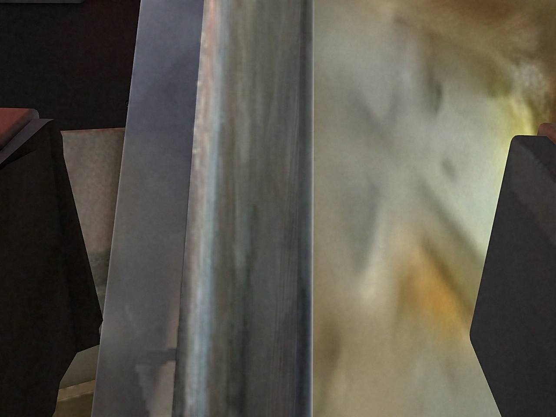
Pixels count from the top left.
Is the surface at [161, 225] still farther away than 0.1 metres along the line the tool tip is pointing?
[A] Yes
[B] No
B
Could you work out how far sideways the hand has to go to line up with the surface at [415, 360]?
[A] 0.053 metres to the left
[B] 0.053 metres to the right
B
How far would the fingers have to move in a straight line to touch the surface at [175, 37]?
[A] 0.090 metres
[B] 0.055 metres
A
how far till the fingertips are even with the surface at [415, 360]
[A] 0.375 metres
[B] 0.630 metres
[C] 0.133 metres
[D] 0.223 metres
C
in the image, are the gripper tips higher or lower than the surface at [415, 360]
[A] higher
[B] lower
A
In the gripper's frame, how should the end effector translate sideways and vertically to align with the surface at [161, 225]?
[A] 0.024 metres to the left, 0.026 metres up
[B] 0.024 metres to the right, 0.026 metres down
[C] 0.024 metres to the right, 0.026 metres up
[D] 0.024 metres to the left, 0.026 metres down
D
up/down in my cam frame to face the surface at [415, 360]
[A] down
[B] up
A
